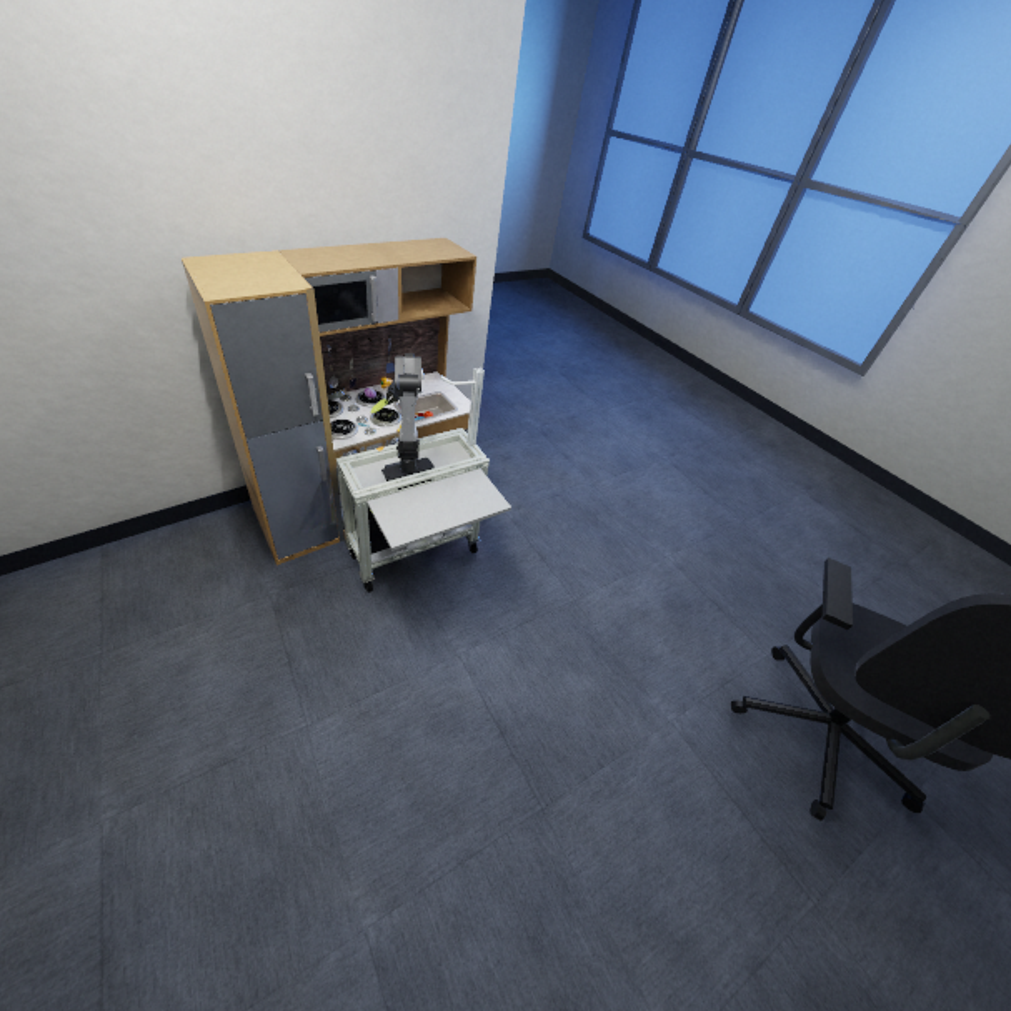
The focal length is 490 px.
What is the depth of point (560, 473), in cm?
290.4
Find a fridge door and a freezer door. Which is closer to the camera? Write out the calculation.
Fridge door: at (308, 492), depth ≈ 205.7 cm
Freezer door: at (287, 385), depth ≈ 171.5 cm
Comparison: 171.5 < 205.7
Answer: freezer door
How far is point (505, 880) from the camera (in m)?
1.45
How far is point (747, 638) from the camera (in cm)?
216.9
